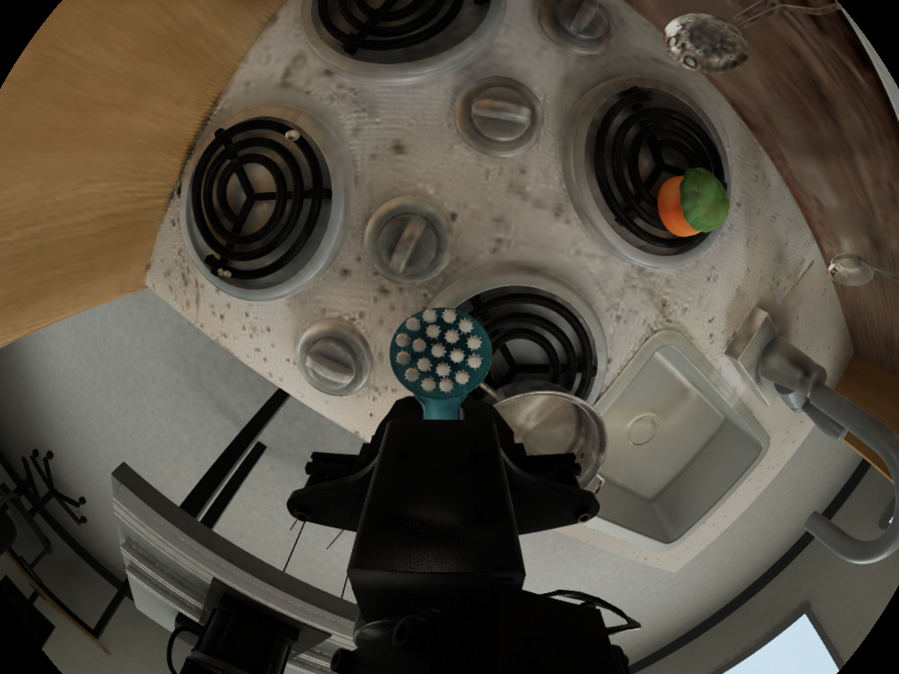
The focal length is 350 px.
* **the green orange toy forward offset from the gripper tips along the gripper's axis:** 19 mm
* **fingertip-to-green orange toy lateral offset:** right by 127 mm
* **fingers-to-green orange toy vertical offset, tool frame:** up by 102 mm
* **fingers to the hob knob at (330, 364) forward along the tool axis:** 58 mm
* **the hob knob at (330, 364) left or right of hand:** left
